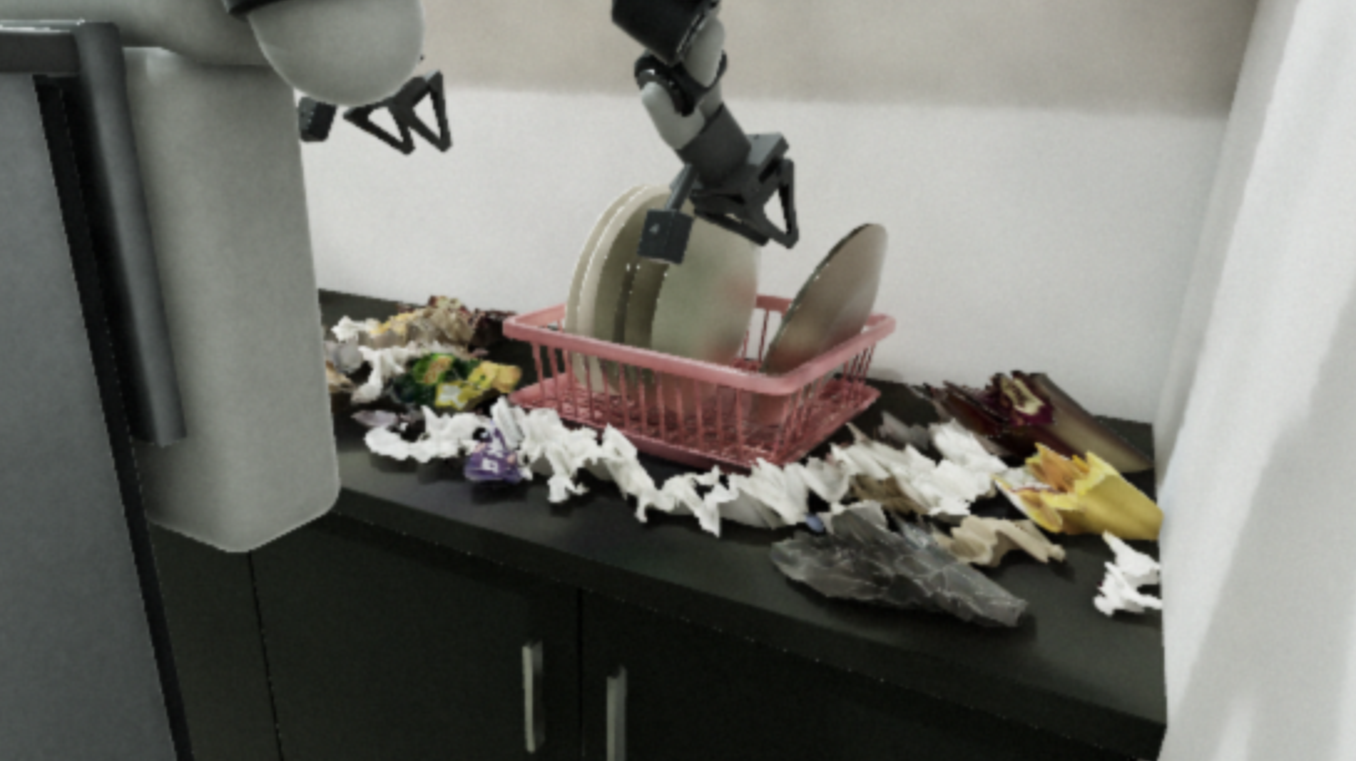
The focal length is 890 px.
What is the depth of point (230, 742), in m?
1.163
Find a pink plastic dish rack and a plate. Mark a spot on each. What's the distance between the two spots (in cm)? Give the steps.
Pink plastic dish rack: at (737, 376), depth ≈ 82.9 cm
Plate: at (822, 307), depth ≈ 84.9 cm
Offset across the image ≈ 10.6 cm
Depth offset = 84.9 - 82.9 = 2.0 cm
Distance = √(offset across the image² + depth offset²) = √(10.6² + 2.0²) = 10.8 cm
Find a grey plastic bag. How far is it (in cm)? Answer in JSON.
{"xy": [884, 558], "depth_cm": 72.2}
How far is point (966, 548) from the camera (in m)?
0.734
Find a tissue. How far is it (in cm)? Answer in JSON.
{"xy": [668, 501], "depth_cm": 79.5}
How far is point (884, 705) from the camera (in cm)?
68.3
